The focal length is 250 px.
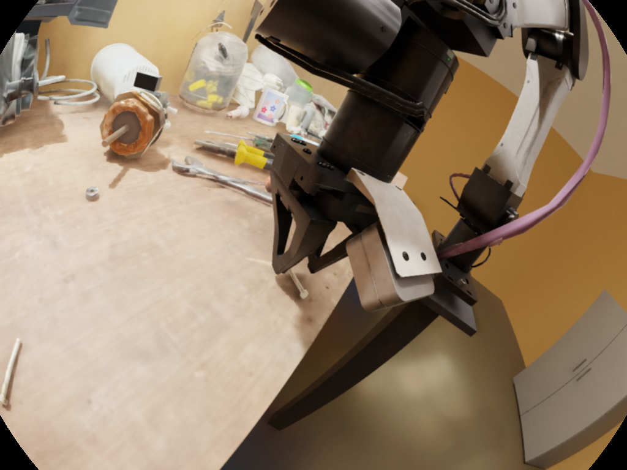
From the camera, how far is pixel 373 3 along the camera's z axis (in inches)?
3.08

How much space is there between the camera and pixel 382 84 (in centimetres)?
12.1

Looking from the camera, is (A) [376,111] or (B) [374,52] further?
(A) [376,111]

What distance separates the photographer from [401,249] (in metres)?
0.114

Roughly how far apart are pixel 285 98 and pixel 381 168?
0.697 m

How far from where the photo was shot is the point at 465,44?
10.3cm

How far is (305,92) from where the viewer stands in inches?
31.07

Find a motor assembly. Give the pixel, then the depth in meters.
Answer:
[145, 122], 0.220 meters

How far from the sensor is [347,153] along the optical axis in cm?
14.2

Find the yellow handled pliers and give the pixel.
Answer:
(228, 149)

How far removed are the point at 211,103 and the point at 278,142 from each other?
1.782 ft

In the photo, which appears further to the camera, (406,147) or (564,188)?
(406,147)

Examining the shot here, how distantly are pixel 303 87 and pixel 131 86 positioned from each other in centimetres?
58.9

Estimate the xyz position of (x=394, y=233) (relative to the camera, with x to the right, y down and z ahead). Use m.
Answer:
(0.039, -0.001, 0.117)

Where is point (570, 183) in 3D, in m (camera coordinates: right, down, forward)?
(0.132, -0.026, 0.077)

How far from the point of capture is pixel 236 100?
0.718 m

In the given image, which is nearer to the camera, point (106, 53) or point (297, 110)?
point (106, 53)

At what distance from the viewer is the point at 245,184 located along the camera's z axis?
1.023ft

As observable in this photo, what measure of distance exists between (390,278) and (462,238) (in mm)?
276
